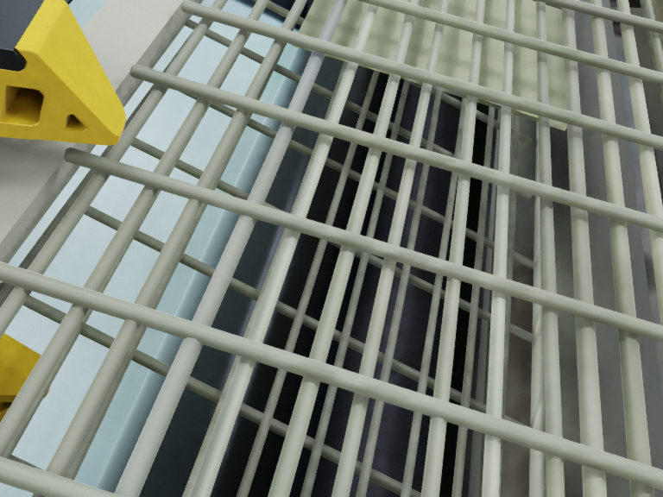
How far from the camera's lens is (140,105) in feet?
1.309

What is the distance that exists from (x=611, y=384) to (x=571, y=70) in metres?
0.124

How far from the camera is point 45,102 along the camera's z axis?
0.259m

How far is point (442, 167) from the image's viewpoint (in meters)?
0.326

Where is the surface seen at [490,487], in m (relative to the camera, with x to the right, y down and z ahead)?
(0.034, 0.051, 0.225)

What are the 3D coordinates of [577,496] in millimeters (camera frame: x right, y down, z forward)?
(80, 81, 343)

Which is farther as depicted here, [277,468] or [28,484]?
[277,468]

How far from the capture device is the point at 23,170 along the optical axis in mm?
284

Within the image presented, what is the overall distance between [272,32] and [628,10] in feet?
0.620

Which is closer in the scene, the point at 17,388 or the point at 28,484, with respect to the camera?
the point at 28,484

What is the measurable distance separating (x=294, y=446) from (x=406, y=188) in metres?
0.118

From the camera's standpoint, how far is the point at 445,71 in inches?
16.38

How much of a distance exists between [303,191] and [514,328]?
149 mm

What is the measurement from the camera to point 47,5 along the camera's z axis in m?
0.270

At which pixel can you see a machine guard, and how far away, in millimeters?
(576, 291), 296 millimeters

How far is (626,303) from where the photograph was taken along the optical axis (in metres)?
0.292

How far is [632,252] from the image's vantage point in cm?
48.3

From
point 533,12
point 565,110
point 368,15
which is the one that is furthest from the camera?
point 533,12
